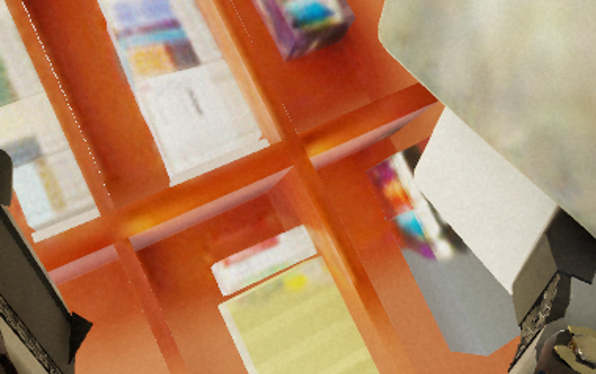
Tell me if the spot at pixel (454, 137) is nearer to the camera than 30 cm.
a: No
b: Yes
Answer: b
Of the two, the spot at pixel (557, 335) and the spot at pixel (551, 175), which is closest to the camera?
a: the spot at pixel (551, 175)
b: the spot at pixel (557, 335)
Answer: b
Work out how far the spot at pixel (446, 150) is from the camera's viewpoint.
a: 7.5 cm
b: 15.6 cm
Answer: b
Range to the spot at pixel (530, 110)?
a: 4.9 cm
b: 10.4 cm
c: 21.8 cm
Answer: b
Depth of the spot at pixel (574, 16) from the viewer?
a: 5.1 cm
b: 15.9 cm
c: 28.0 cm
d: 9.0 cm
Answer: d
How far off is the spot at pixel (501, 55) from whoever took this picture?
a: 16.4 cm
b: 10.5 cm
Answer: b
